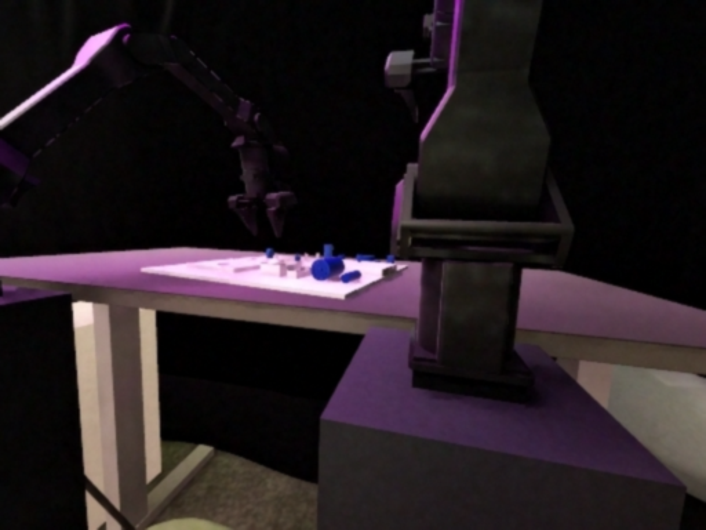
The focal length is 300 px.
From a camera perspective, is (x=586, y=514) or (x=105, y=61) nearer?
(x=586, y=514)

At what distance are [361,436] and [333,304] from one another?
0.210 m

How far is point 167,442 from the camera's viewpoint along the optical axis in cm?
120.1

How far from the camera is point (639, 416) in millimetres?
733

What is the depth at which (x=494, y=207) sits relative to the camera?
17.0 cm

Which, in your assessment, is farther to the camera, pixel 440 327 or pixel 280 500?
pixel 280 500

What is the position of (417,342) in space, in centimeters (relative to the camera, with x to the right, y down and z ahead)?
(4.1, 4.9, 18.7)

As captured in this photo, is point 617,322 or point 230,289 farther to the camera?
point 230,289

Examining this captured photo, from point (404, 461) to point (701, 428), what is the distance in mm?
1029

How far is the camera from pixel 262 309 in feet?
1.117

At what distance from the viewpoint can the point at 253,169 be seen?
0.662 metres

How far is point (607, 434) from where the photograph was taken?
134mm

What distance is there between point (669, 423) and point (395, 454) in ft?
3.240

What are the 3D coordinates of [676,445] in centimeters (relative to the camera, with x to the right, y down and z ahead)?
(73.4, 40.8, 67.0)

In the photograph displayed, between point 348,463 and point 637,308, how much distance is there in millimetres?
447

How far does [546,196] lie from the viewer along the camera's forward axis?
16.3 centimetres

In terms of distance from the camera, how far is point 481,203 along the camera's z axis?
0.557 feet
